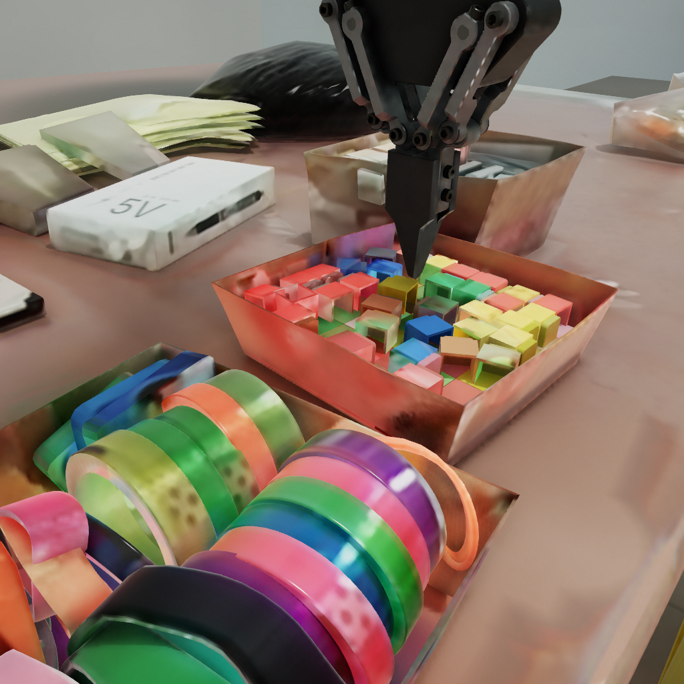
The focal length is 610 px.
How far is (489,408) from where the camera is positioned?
0.220 m

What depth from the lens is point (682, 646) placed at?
71.1cm

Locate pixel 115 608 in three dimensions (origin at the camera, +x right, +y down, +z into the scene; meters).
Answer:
(-0.044, 0.052, 0.118)

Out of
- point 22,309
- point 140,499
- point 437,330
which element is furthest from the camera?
point 22,309

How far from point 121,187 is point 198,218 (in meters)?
0.075

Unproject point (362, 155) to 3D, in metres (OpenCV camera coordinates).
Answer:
(0.013, -0.118, 0.386)

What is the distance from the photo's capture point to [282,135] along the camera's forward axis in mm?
717

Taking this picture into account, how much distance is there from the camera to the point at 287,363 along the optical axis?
26.4 centimetres

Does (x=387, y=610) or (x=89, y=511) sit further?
(x=89, y=511)

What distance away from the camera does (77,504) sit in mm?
133

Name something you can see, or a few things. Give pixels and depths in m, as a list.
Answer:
- pink tape (336, 614): 0.120 m
- black ring (167, 600): 0.116 m
- pink band (65, 532): 0.130 m
- small white box (178, 222): 0.384 m
- purple tape (398, 481): 0.153 m
- green tape (405, 586): 0.138 m

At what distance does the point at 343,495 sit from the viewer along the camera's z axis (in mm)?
142

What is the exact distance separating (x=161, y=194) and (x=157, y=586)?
349mm

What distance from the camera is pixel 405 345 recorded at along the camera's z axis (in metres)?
0.243

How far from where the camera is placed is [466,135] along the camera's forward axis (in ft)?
0.785

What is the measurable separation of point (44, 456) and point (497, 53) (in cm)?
20.0

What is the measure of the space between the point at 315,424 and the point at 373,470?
0.043m

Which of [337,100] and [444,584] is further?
[337,100]
